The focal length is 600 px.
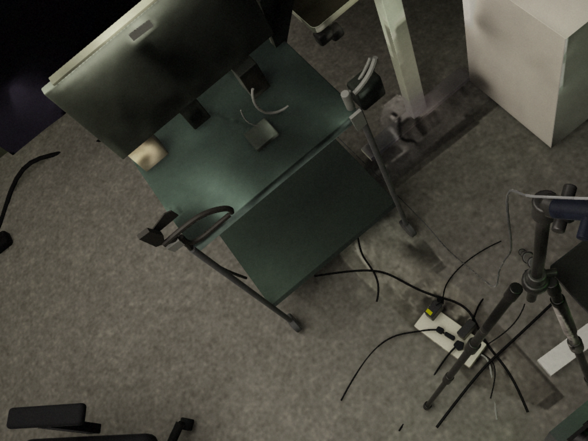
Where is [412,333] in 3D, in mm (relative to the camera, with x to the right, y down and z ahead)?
(427, 406, 2154)

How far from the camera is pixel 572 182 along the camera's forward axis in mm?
2177

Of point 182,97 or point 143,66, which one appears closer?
point 143,66

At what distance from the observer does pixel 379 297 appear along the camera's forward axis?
224.5 cm

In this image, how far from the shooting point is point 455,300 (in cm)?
215.1

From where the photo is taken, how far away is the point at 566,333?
52.21 inches

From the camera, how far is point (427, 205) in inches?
91.54

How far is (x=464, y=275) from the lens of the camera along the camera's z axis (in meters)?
2.175

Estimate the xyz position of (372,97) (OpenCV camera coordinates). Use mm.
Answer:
(210, -326, 1591)

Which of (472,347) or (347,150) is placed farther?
(347,150)

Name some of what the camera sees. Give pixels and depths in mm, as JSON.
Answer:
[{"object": "chair", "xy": [48, 414], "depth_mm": 1710}, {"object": "power strip", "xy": [453, 342], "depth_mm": 2069}, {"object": "computer workstation", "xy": [194, 68], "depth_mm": 1519}, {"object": "light stand", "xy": [572, 208], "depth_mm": 798}]

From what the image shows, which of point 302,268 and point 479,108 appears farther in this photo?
point 479,108

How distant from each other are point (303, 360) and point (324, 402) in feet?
0.561

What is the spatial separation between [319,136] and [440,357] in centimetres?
98.0

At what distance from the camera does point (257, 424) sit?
2.209 metres

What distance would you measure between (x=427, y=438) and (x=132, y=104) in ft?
4.672

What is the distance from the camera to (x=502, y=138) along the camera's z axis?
7.650 ft

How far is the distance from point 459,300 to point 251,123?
3.372ft
